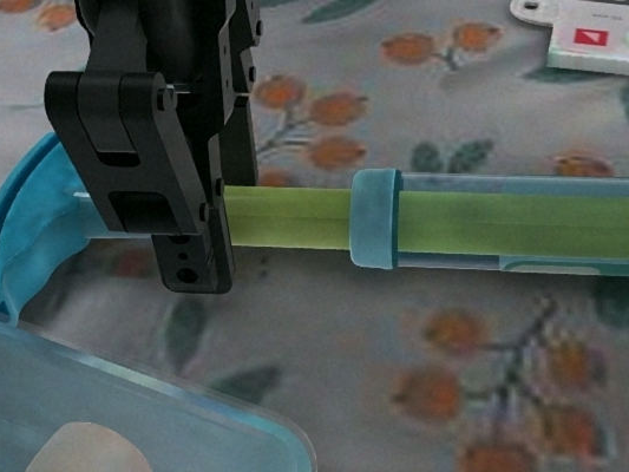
Q: The blue green toy located at (459, 221) to pixel (187, 277), how far?
A: 83 millimeters
Q: Give me the depth of pixel (187, 277).
A: 300 millimeters
Q: How far does pixel (98, 138) lie from the point of view of this shot?
A: 225 millimeters
Q: Checking: how far is the blue green toy located at (459, 221) from my camera right now?
A: 300 millimeters
Q: What's the z-distance of pixel (11, 248) from the camera?
A: 307 millimeters
